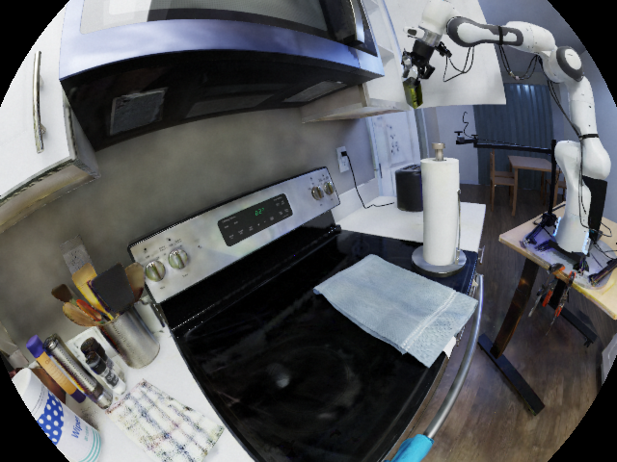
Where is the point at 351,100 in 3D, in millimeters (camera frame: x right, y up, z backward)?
(146, 445, -685)

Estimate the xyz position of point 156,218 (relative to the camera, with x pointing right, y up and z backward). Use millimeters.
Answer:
(-429, 37, -549)

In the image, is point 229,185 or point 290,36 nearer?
point 290,36

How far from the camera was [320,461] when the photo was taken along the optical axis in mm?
211

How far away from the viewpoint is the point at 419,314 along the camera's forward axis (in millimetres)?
410

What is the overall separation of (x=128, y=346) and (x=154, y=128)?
0.554m

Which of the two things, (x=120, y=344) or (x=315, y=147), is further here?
(x=315, y=147)

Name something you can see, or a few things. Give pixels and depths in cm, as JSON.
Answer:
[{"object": "oven door handle", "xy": [446, 403], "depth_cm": 28.7}, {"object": "light blue towel", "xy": [399, 296], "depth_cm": 48.9}, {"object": "white striped cloth", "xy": [160, 436], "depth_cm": 23.5}, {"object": "oil bottle", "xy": [415, 102], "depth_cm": 74.4}, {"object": "spatula", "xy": [114, 294], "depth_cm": 33.8}, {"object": "paper towel roll", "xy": [442, 182], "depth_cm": 47.0}]

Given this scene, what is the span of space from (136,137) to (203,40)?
0.407 metres

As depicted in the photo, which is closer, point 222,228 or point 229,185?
point 222,228

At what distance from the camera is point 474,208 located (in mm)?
869

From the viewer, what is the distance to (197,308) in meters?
0.586

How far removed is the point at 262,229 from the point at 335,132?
648 mm

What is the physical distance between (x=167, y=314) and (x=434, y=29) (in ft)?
3.848

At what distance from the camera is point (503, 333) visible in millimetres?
811

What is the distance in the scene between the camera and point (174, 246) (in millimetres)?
500

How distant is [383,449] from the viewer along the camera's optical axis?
8.22 inches

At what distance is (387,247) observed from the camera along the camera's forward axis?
746mm
